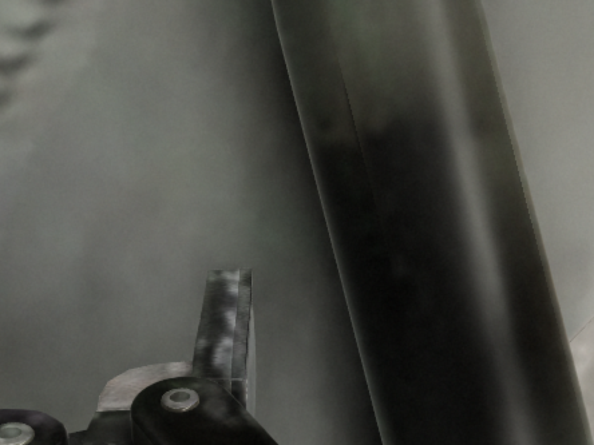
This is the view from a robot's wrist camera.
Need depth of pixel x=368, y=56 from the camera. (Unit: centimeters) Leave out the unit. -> 17.3
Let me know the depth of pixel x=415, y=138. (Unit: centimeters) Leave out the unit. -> 17.3
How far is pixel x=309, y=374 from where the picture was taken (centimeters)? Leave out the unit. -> 20.8
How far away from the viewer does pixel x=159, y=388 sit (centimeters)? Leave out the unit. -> 12.3
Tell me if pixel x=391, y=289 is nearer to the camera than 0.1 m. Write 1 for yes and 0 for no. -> 0
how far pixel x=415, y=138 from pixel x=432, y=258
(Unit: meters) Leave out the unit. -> 0.021
